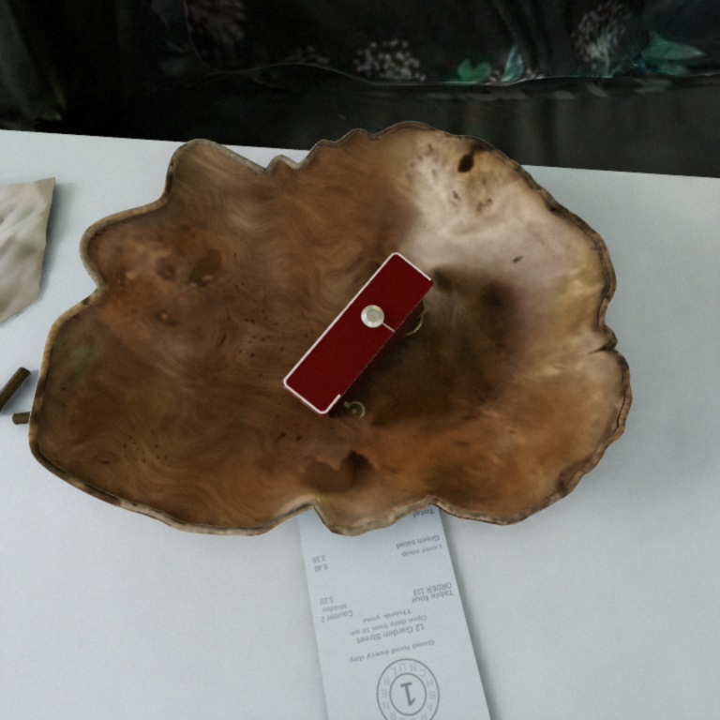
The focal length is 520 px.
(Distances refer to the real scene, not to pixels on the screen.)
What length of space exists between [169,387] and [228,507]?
0.262 ft

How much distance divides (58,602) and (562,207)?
1.176ft

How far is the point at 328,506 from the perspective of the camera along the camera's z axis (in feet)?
0.833

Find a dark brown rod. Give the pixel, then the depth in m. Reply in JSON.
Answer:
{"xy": [15, 383], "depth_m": 0.322}

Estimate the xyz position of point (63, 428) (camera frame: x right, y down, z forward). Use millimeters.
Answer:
(-154, 36, 268)

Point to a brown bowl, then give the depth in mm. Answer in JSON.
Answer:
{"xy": [517, 406], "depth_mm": 279}

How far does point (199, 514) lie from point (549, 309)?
8.51 inches

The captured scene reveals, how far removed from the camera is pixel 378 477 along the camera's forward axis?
0.267 meters

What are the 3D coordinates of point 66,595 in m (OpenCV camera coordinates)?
(-0.163, 0.130, 0.285)

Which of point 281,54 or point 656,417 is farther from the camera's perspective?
point 281,54

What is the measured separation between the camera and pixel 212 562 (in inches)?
11.38

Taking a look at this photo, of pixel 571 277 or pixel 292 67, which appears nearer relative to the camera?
pixel 571 277

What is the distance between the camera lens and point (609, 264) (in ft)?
0.906

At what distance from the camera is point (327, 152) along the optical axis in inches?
12.95

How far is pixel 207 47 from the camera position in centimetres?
62.2

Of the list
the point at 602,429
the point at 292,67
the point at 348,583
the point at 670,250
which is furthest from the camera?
the point at 292,67

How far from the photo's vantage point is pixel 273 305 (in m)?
0.321

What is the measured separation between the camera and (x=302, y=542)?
11.37 inches

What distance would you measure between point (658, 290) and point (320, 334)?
22.3 centimetres
